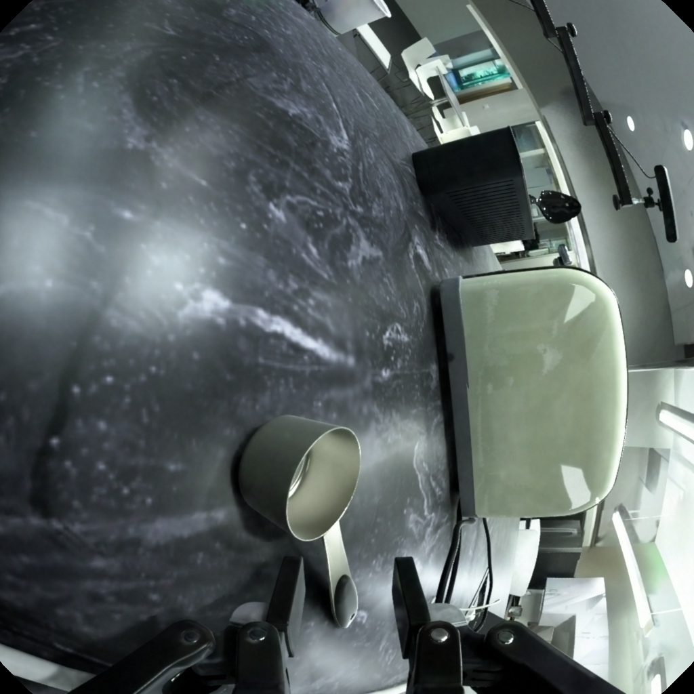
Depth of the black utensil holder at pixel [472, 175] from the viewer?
27.1 cm
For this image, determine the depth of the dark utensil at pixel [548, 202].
39.8 cm
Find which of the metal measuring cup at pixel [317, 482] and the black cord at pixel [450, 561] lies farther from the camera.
the black cord
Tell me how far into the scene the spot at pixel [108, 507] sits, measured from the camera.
6.6 cm
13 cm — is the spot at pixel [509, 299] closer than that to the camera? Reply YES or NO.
NO
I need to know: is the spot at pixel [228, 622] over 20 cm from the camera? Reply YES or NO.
NO
